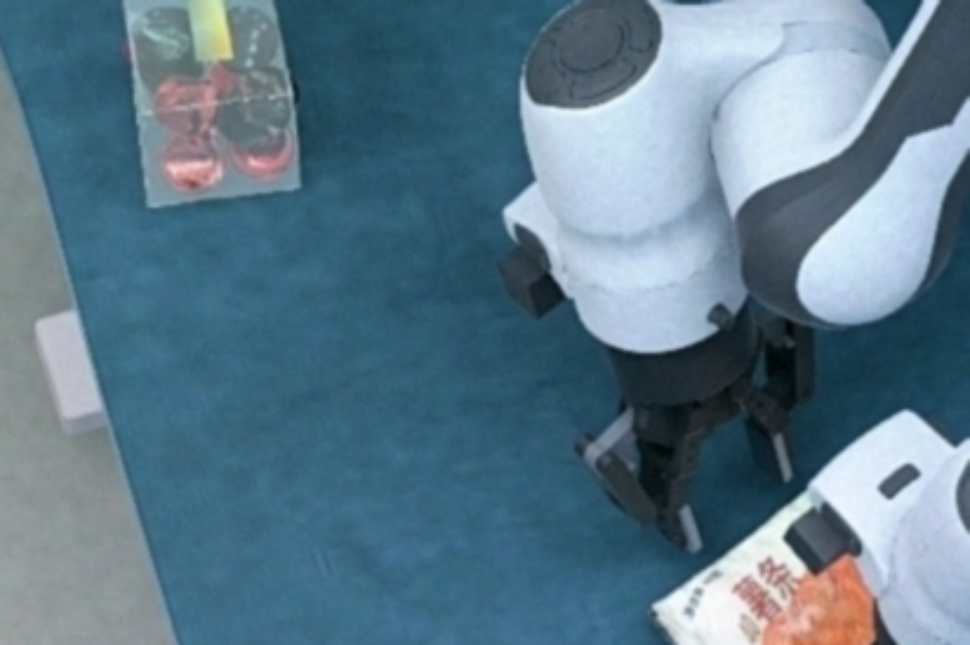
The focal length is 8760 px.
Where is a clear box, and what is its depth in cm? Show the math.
Position in the image: (191, 128)
Endpoints: (137, 104), (296, 84)
Size in the image = sqrt((296 - 137)^2 + (104 - 84)^2) = 160 px
Actual size ≈ 8.1 cm
Depth = focal length * actual size / size in the image = 8760 * 8.1 / 160 = 443.5 cm
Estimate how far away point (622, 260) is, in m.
4.209
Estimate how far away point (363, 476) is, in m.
4.440
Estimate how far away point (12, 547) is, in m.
5.258
